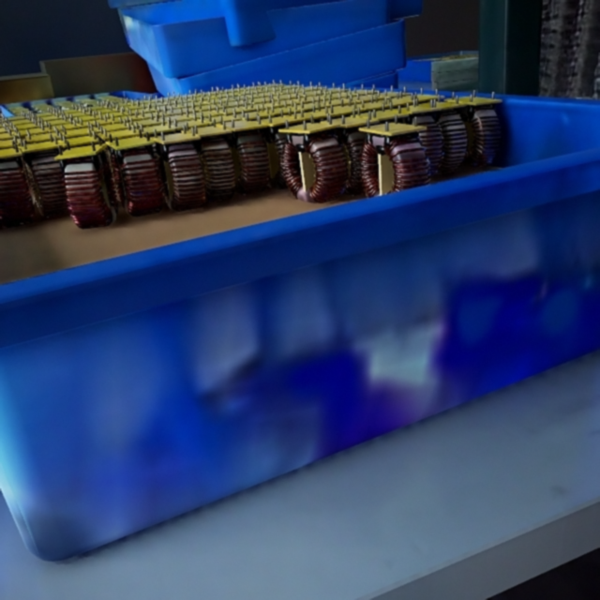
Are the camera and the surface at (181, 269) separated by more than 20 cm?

no

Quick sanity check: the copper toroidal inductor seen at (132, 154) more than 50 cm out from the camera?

no

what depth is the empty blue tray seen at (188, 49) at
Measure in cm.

around 56.2 cm

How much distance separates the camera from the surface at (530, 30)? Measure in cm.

around 54.8 cm

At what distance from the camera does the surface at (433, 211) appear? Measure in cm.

around 16.1 cm

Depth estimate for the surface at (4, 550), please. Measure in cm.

around 16.9 cm

